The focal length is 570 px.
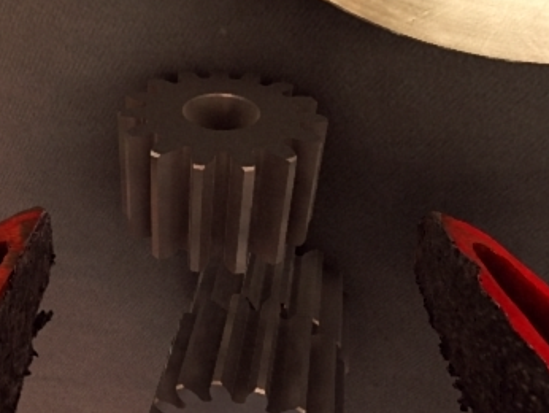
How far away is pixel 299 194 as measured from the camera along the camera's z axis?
0.116 m

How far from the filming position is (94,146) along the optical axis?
150 mm

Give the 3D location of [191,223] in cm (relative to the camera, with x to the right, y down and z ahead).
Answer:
(-1.6, 0.3, 10.6)

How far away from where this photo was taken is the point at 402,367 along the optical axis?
0.605 feet

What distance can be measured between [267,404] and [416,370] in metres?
0.077

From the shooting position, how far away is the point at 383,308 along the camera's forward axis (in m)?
0.172

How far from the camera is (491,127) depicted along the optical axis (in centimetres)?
13.5

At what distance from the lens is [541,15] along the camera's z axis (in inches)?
3.40

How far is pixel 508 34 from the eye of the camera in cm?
8.8

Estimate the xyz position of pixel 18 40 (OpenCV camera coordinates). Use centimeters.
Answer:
(-6.5, -4.2, 13.2)

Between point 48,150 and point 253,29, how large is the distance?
2.72 inches

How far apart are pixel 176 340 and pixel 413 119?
7.5 cm

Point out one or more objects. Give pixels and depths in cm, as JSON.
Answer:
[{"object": "gear", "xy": [238, 410], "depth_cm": 12.3}]

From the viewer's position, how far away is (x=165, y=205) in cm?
10.7
